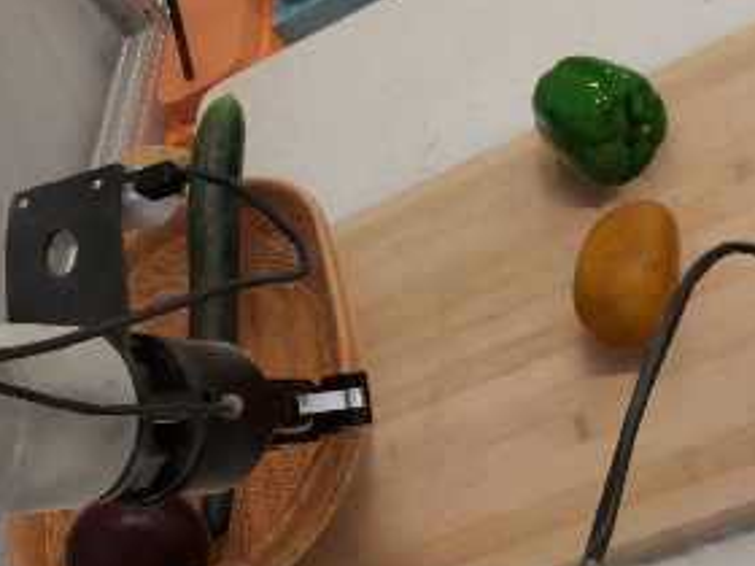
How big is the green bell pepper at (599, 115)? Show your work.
True span ≈ 9.1 cm
Edges: (553, 69), (648, 164)
Span in pixels = √((648 - 553)² + (164 - 69)²) = 134 px
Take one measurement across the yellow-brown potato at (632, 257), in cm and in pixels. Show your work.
True span ≈ 9.3 cm
Edges: (594, 341), (659, 202)
Span in pixels = √((659 - 594)² + (341 - 202)²) = 153 px
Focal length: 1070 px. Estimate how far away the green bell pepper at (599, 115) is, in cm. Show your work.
Depth = focal length × true span / span in pixels = 1070 × 9.1 / 134 = 72.7 cm
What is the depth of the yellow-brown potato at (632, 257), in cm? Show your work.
Depth = focal length × true span / span in pixels = 1070 × 9.3 / 153 = 65.0 cm
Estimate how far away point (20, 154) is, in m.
1.162
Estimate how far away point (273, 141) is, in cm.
102.3
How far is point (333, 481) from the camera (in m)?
0.616
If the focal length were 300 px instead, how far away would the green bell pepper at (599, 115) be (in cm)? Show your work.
Depth = focal length × true span / span in pixels = 300 × 9.1 / 134 = 20.4 cm
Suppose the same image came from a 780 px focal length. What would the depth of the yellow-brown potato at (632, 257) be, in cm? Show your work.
Depth = focal length × true span / span in pixels = 780 × 9.3 / 153 = 47.4 cm
